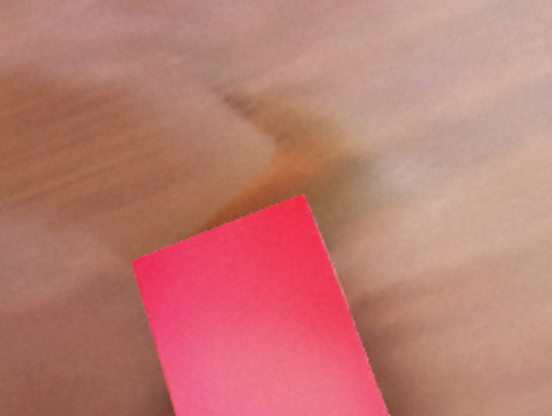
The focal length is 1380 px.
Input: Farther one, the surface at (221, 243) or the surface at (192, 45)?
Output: the surface at (192, 45)
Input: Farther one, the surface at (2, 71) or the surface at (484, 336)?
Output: the surface at (2, 71)
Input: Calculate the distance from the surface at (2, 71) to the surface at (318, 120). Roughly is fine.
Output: 3 inches
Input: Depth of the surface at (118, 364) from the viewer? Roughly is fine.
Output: 10 inches
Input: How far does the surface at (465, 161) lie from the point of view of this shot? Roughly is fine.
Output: 10 inches
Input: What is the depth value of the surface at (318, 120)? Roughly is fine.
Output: 10 inches
